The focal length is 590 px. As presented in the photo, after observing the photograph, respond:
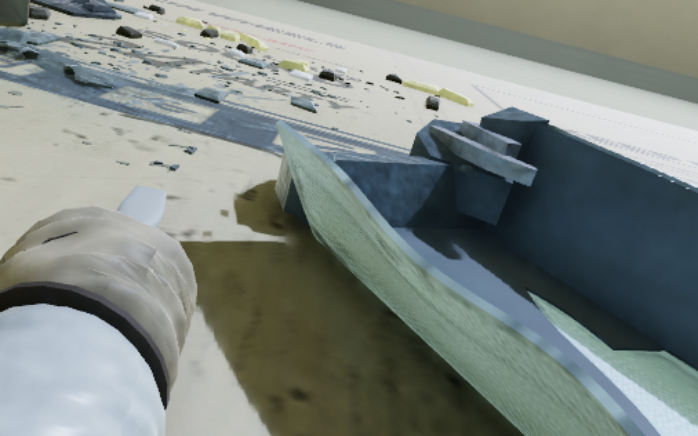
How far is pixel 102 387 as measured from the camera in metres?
0.054

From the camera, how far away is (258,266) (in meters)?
0.141

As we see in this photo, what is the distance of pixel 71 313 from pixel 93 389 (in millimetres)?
11

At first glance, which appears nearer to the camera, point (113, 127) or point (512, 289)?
point (512, 289)

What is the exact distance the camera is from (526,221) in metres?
0.192

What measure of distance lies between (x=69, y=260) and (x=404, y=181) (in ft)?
0.401

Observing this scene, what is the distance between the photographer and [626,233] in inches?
6.60

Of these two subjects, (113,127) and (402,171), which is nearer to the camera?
(402,171)

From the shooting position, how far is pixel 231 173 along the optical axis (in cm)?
19.8

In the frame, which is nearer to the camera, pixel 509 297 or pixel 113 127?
pixel 509 297

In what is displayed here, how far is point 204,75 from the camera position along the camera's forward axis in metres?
0.349

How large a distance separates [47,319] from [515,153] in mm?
155

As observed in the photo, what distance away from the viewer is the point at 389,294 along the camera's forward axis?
0.131 meters

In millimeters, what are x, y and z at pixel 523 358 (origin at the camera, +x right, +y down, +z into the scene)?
(24, 20, 87)

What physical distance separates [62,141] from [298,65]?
29.4cm

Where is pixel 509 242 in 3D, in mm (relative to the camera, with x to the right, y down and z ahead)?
(50, 7, 195)

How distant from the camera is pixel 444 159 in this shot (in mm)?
190
